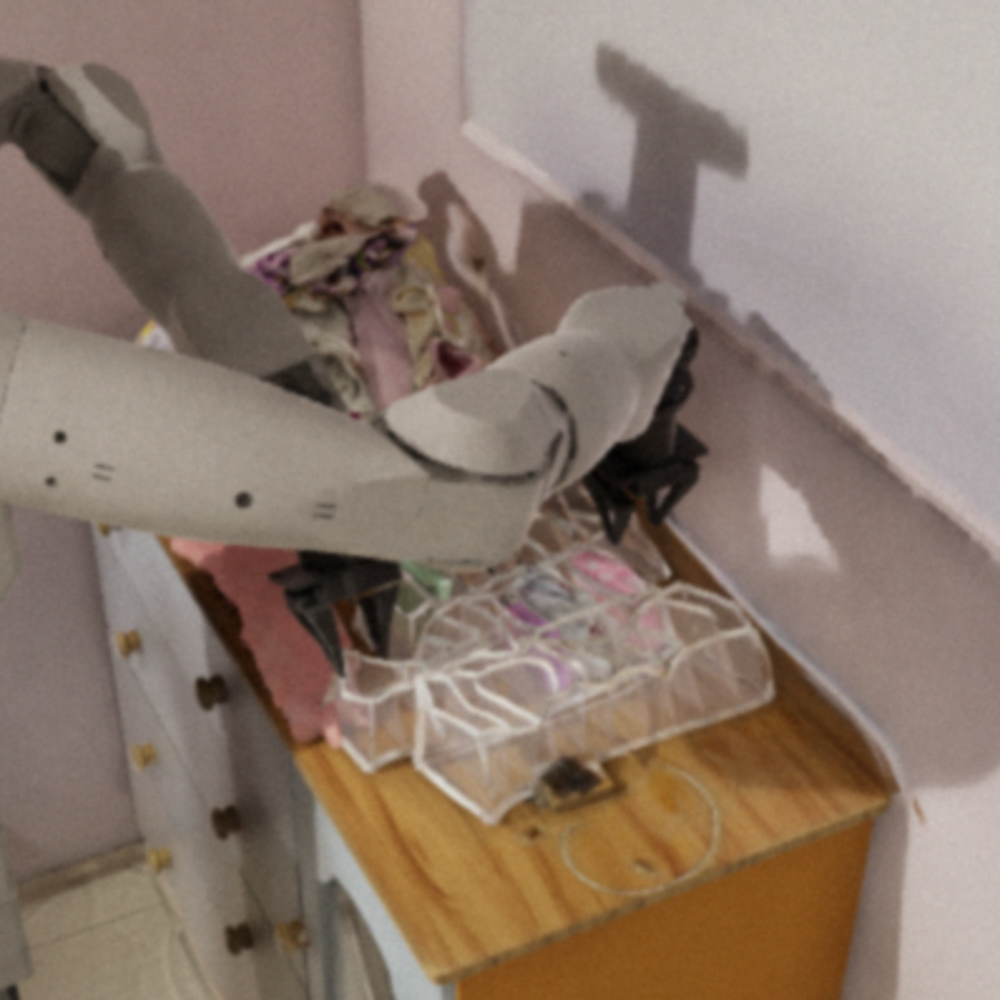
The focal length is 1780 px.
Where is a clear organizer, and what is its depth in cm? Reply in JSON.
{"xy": [586, 697], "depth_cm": 157.2}
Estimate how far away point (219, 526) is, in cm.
107.9
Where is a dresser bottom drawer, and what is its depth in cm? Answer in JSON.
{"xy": [187, 883], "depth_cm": 243.2}
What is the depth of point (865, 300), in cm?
142.5
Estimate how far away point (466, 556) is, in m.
1.131
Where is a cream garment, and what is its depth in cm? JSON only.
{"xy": [420, 317], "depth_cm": 193.8}
